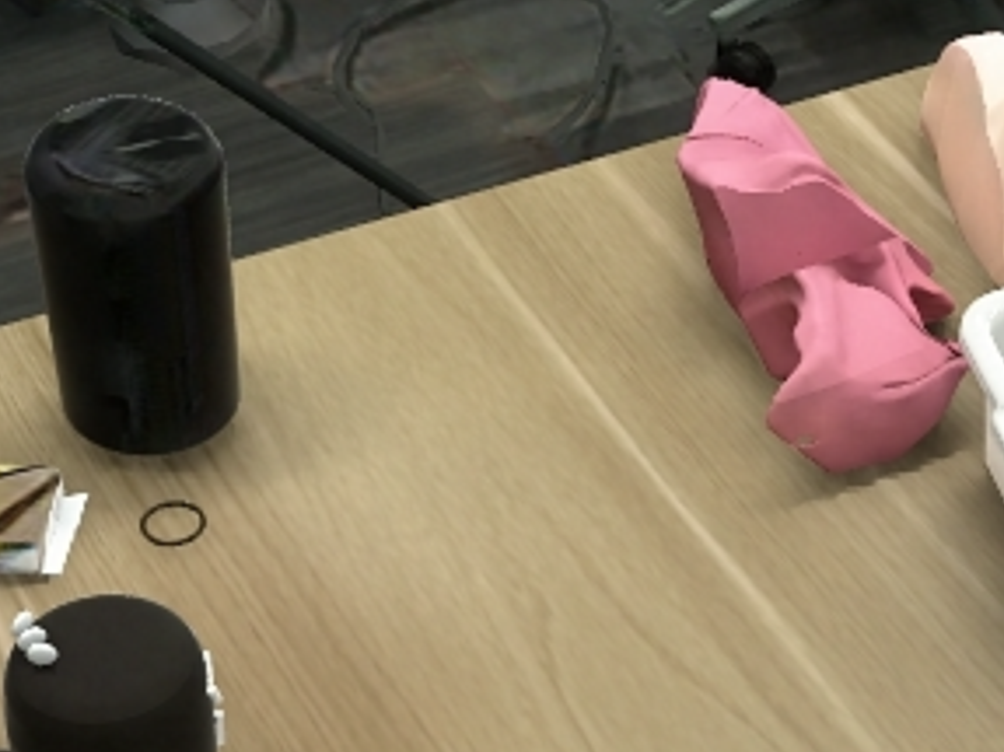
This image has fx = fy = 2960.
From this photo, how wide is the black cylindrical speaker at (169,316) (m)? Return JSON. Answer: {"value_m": 0.10}
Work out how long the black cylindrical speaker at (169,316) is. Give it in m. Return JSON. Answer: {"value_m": 0.19}
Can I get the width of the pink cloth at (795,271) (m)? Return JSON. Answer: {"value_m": 0.10}
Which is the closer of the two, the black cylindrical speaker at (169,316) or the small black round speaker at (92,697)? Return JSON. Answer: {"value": "small black round speaker"}
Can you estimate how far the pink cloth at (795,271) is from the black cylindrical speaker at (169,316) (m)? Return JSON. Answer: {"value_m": 0.35}
